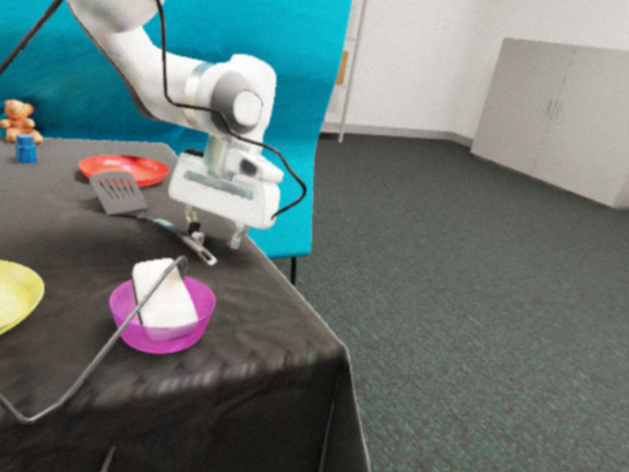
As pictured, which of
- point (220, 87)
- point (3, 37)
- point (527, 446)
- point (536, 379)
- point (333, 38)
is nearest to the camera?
point (220, 87)

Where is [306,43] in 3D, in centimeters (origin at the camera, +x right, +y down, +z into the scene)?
(-2.4, -57.1, 140.0)

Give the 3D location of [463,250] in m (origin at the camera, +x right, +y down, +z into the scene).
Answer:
(0.797, 0.075, 2.527)

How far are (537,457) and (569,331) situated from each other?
81.4 centimetres

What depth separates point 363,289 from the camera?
193.6cm

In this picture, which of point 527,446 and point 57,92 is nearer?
point 57,92

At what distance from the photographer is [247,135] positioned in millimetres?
728

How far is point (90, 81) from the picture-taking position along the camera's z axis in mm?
1201

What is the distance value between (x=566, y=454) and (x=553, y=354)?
0.51 meters

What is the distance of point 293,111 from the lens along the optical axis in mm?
1513

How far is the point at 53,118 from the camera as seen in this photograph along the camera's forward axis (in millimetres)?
1220

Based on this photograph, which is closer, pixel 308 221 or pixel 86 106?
pixel 86 106

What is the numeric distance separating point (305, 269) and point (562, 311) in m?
1.13

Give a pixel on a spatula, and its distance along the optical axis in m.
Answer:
(111, 208), 0.852 m

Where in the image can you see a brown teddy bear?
(14, 128)

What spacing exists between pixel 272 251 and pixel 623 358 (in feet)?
4.51

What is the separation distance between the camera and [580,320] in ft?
6.57

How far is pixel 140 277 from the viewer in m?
0.55

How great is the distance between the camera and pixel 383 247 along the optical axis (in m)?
2.38
